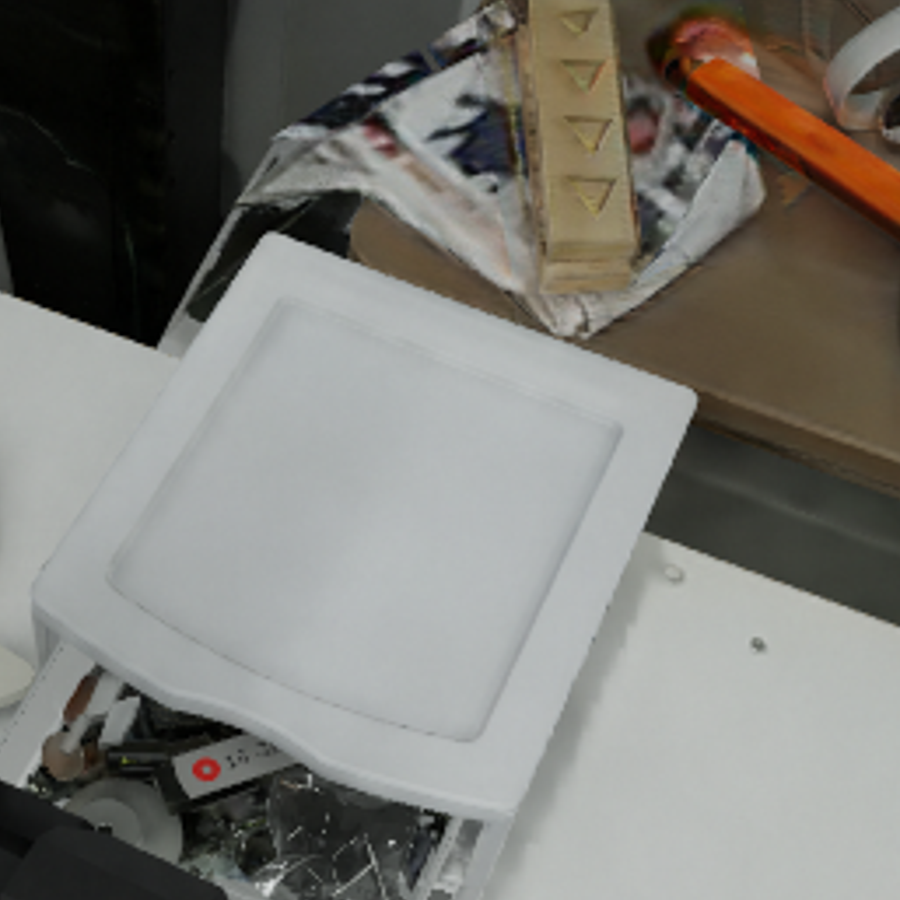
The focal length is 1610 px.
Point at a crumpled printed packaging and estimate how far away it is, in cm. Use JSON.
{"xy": [471, 208], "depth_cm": 98.3}
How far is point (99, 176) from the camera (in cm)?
160.6
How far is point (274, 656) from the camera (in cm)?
54.0
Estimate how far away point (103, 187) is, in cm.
161.6
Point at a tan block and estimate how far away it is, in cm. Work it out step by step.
Position in the image: (586, 50)
Endpoints: (525, 143), (629, 133)
Span in the image = √((629 − 525)² + (143 − 133)²) = 104 px
Actual span ≈ 6.7 cm
Depth = focal length × actual span ÷ span in the image = 1610 × 6.7 ÷ 104 = 103.7 cm
